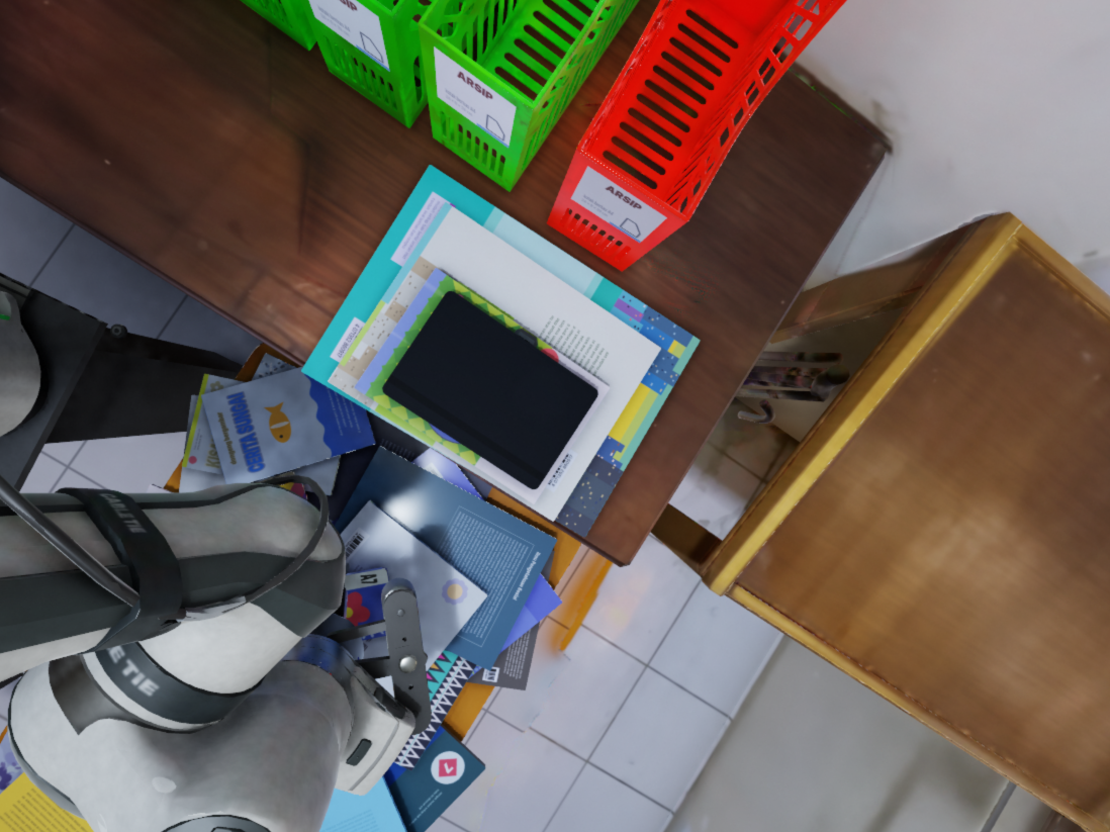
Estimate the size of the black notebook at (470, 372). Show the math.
Physical span ≈ 14.1 cm
Opposite edges: (415, 337), (570, 437)
Span in pixels = √((570 - 415)² + (437 - 337)²) = 184 px
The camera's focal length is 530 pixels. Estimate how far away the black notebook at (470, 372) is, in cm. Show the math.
Distance from the camera = focal length × physical span / span in pixels = 530 × 14.1 / 184 = 40.6 cm
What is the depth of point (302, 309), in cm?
42.6
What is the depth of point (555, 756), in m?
1.377
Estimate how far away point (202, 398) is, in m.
0.595
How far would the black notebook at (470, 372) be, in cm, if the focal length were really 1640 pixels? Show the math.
Distance from the camera = focal length × physical span / span in pixels = 1640 × 14.1 / 184 = 125.7 cm
